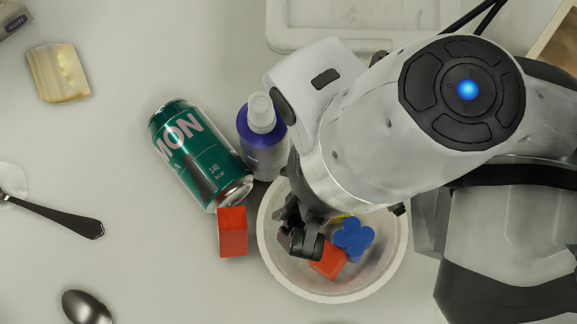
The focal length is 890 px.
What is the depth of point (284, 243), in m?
0.735
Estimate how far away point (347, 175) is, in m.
0.583
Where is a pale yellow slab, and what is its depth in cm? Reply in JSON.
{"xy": [54, 88], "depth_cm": 100.0}
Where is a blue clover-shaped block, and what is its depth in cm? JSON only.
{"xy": [362, 238], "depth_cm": 90.9}
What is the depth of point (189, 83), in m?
1.008
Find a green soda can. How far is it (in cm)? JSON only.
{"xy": [202, 169], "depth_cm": 91.6}
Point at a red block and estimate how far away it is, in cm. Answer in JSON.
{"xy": [230, 222], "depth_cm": 89.8}
